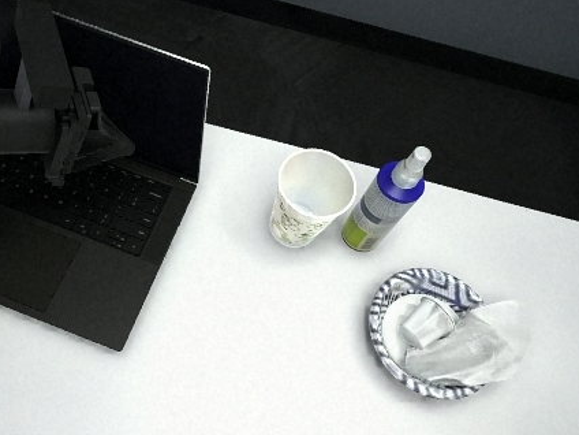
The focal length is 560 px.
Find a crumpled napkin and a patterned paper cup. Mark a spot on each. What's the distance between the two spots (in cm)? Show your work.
Crumpled napkin: pixel (493, 333), depth ≈ 62.9 cm
Patterned paper cup: pixel (310, 181), depth ≈ 67.8 cm
Offset in the image plane ≈ 26.4 cm
Depth offset = 67.8 - 62.9 = 4.9 cm
Straight-line distance = √(offset in the image plane² + depth offset²) = √(26.4² + 4.9²) = 26.9 cm
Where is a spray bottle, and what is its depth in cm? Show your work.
Pixel: (391, 197)
Edge pixels: (363, 194), (398, 221)
Size in the image = √((398 - 363)² + (221 - 194)²) = 44 px
Actual size ≈ 4.9 cm
Distance from the camera = focal length · actual size / size in the image = 560 · 4.9 / 44 = 62.4 cm
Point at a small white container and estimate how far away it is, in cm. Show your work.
Pixel: (430, 324)
Edge pixels: (409, 343), (443, 308)
Size in the image = √((443 - 409)² + (343 - 308)²) = 49 px
Actual size ≈ 5.7 cm
Distance from the camera = focal length · actual size / size in the image = 560 · 5.7 / 49 = 65.1 cm
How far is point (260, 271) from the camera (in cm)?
68.1
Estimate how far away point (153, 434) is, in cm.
58.4
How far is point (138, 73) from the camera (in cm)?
55.3
